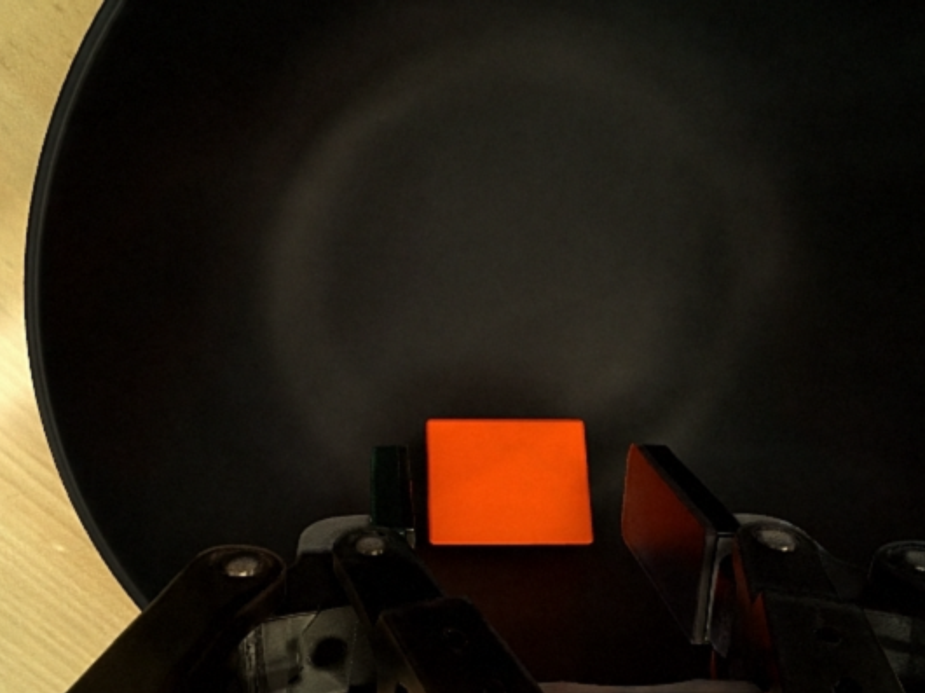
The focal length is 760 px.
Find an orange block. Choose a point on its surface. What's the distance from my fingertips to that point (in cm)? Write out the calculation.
Where the fingertips would meet: at (510, 487), depth ≈ 16.2 cm
Orange block: at (465, 470), depth ≈ 17.1 cm
Forward = object depth - fingertip depth = 17.1 - 16.2 = 0.9 cm
Right of the fingertips ≈ -0.9 cm
Down from the fingertips ≈ -0.2 cm
Total distance = sqrt(forward^2 + right^2 + down^2) = sqrt(0.9^2 + (-0.9)^2 + (-0.2)^2) = 1.3 cm
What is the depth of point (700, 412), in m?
0.185
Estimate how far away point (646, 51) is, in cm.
15.9
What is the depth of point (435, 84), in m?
0.164
